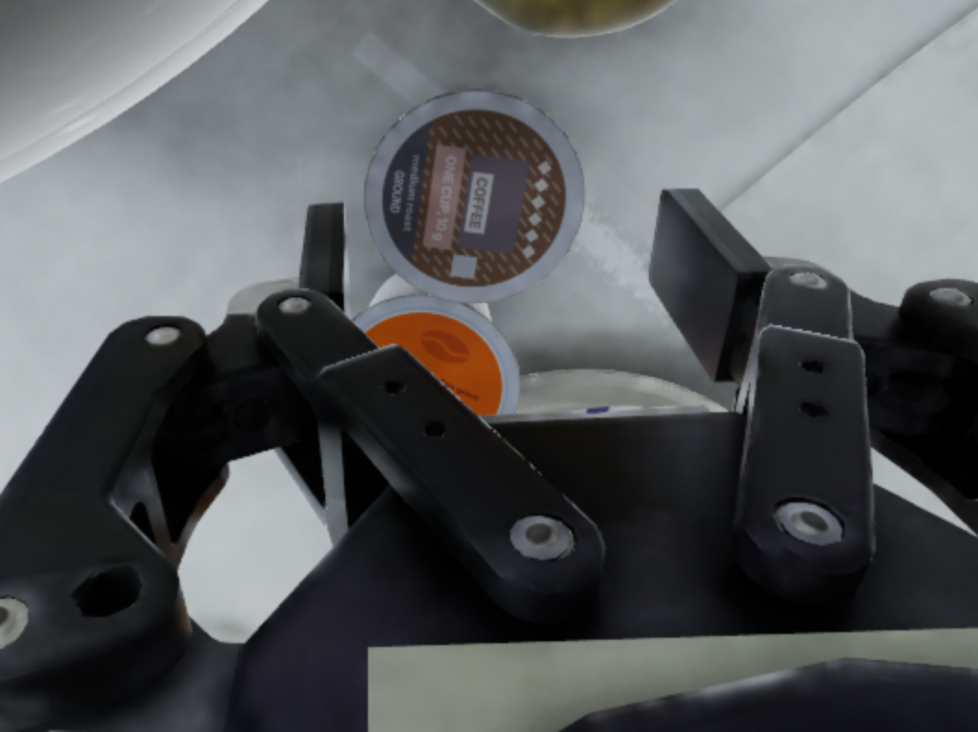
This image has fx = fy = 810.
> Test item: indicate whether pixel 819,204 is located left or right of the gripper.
Right.
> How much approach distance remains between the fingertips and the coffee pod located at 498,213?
17 mm.
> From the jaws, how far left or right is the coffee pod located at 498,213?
3 mm right.
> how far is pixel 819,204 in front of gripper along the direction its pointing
48 mm.
